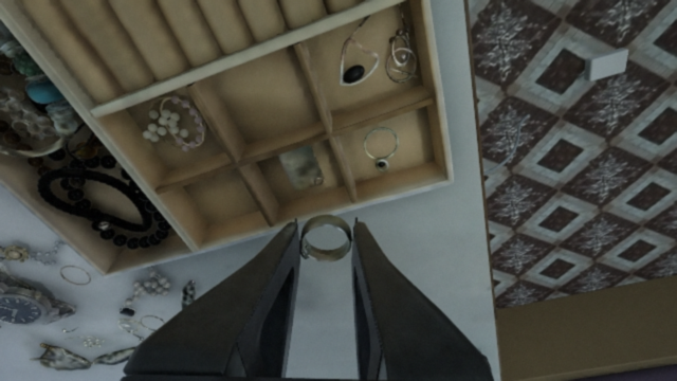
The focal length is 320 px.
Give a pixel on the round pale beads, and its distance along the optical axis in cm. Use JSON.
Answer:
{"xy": [156, 138], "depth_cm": 15.7}

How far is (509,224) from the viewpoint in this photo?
116.6 cm

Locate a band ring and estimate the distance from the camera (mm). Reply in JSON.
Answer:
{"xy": [306, 248], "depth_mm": 128}

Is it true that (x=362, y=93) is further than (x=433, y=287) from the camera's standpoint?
No

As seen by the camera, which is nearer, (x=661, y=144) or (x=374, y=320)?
(x=374, y=320)

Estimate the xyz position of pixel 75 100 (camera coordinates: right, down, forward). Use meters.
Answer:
(-0.109, -0.038, 0.131)

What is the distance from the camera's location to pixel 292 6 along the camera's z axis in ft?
0.389

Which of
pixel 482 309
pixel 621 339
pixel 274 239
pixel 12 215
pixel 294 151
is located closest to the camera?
pixel 274 239

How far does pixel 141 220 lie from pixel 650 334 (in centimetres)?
169.0

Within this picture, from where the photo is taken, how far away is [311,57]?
14.3 centimetres

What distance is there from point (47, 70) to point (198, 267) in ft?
0.464

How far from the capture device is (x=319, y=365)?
29.4cm

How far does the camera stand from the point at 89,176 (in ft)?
0.515

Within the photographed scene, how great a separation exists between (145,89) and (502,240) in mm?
1311

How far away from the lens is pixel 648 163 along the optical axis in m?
1.027

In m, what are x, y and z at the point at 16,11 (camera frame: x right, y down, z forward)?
(-0.119, -0.066, 0.117)

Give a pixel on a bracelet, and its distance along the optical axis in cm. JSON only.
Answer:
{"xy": [84, 147], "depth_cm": 15.8}

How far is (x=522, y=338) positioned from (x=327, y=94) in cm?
152.6

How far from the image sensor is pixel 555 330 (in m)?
1.285

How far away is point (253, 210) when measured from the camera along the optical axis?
190 millimetres
